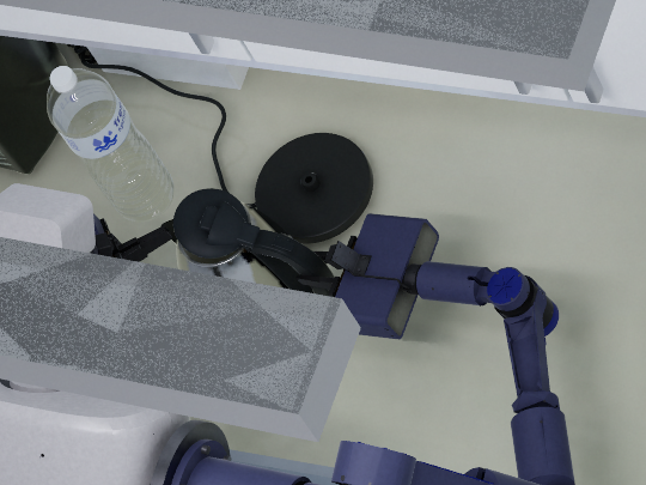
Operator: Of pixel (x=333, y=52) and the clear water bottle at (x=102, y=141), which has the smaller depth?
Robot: pixel (x=333, y=52)
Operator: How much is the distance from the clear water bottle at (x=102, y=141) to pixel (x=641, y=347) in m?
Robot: 0.73 m
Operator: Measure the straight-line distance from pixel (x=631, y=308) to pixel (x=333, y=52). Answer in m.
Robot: 1.92 m
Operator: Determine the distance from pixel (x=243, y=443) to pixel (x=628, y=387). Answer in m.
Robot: 0.50 m
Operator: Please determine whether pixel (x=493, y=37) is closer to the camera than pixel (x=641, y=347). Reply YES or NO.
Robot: YES
